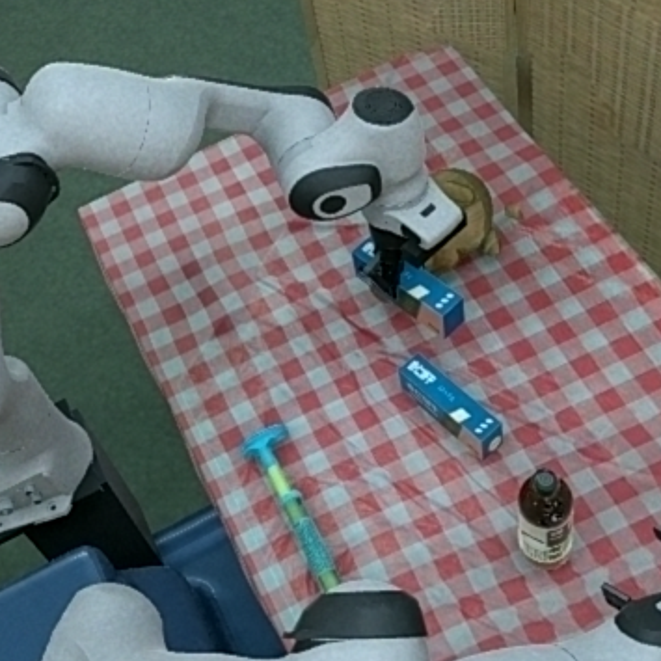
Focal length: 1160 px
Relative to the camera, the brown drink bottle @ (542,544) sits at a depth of 144 centimetres.
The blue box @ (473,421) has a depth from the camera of 158 centimetres.
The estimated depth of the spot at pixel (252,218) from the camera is 190 centimetres.
